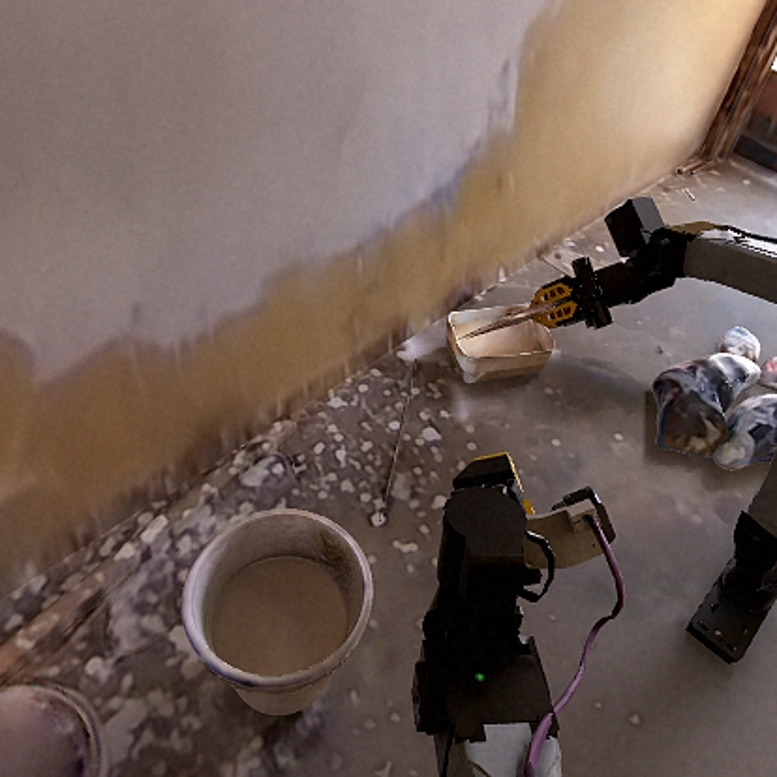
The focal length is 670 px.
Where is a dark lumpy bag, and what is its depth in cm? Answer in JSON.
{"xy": [680, 385], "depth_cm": 111.3}
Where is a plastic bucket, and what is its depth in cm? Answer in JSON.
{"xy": [297, 599], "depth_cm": 73.1}
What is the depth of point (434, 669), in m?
0.446
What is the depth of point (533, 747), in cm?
38.0
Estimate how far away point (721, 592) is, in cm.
89.7
